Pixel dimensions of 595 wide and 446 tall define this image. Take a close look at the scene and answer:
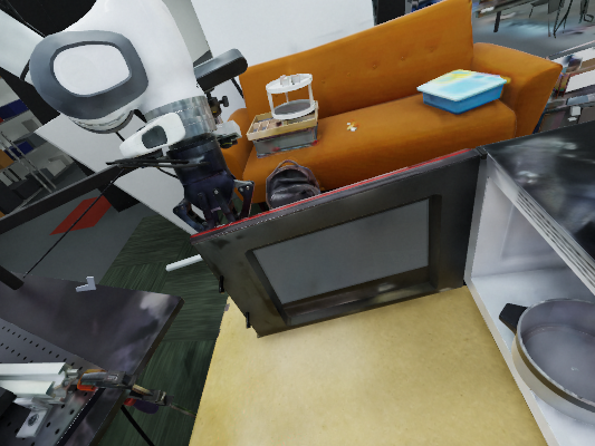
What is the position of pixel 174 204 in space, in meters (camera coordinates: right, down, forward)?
(-0.804, -0.121, 1.790)

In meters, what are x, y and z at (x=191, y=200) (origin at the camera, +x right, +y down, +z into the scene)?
(-0.163, -0.035, 0.422)

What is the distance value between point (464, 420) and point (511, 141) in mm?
367

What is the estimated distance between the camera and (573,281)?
0.449 metres

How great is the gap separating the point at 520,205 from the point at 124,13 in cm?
47.1

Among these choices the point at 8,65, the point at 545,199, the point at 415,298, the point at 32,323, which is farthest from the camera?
the point at 32,323

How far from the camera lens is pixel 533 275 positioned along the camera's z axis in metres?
0.470

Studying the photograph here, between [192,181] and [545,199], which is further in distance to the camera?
[192,181]

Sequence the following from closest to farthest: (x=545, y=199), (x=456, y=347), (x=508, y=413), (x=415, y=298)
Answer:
(x=545, y=199), (x=508, y=413), (x=456, y=347), (x=415, y=298)

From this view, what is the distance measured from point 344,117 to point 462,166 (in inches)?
68.69

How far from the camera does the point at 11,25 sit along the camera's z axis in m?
0.329

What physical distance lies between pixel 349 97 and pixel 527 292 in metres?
1.830

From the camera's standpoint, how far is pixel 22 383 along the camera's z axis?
40.5cm

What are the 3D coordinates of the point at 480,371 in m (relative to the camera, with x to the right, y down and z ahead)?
(0.265, 0.218, 0.440)

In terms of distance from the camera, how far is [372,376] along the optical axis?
1.530ft

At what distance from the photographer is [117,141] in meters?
1.684

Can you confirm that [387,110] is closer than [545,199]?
No

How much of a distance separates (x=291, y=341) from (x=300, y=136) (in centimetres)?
141.6

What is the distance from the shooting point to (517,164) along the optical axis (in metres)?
0.324

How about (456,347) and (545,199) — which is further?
(456,347)

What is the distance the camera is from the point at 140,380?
4.408 ft

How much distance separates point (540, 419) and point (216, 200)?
490 millimetres

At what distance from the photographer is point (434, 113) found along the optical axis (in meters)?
1.669
